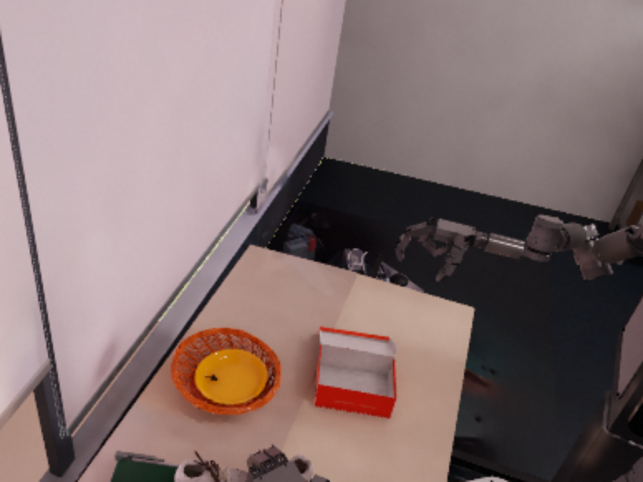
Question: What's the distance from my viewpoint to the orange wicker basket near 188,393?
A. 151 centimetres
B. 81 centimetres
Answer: A. 151 centimetres

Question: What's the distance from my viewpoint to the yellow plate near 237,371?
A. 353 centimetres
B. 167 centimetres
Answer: B. 167 centimetres

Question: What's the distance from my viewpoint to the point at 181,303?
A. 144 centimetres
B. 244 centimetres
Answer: B. 244 centimetres

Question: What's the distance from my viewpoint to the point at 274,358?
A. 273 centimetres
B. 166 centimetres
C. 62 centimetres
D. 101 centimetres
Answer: B. 166 centimetres

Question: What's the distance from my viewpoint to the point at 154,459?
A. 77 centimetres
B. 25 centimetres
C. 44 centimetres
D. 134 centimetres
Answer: D. 134 centimetres

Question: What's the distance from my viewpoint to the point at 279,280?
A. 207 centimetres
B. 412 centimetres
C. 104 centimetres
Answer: A. 207 centimetres

